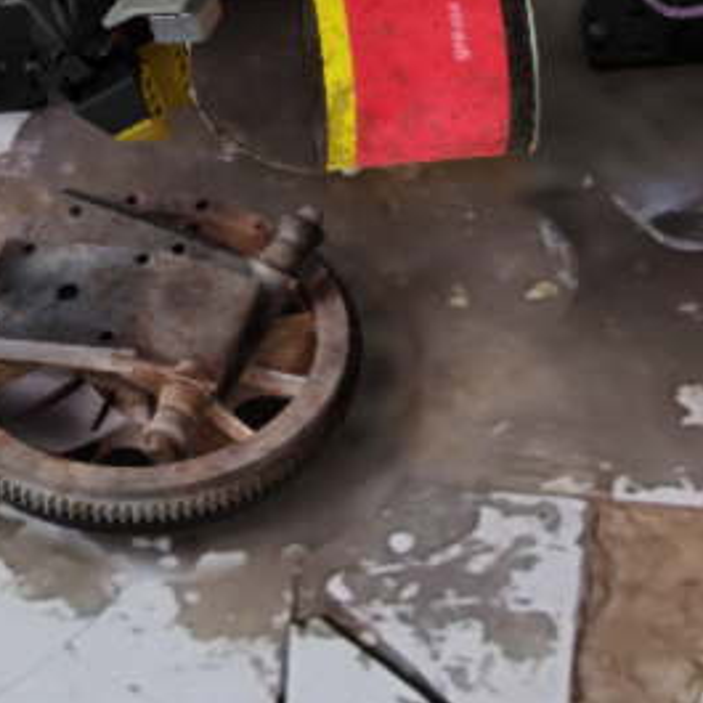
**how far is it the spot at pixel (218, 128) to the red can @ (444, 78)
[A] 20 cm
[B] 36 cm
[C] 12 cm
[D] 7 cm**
A

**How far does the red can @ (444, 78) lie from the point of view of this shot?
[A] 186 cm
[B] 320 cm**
B

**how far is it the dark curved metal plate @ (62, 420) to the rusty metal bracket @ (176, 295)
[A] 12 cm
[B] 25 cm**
A

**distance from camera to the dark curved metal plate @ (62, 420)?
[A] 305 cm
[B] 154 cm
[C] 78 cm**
A

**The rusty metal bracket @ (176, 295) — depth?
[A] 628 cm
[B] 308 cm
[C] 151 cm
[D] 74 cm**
B

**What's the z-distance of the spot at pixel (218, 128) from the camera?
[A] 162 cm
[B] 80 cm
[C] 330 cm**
C

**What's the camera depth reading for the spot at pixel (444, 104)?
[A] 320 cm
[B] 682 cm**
A

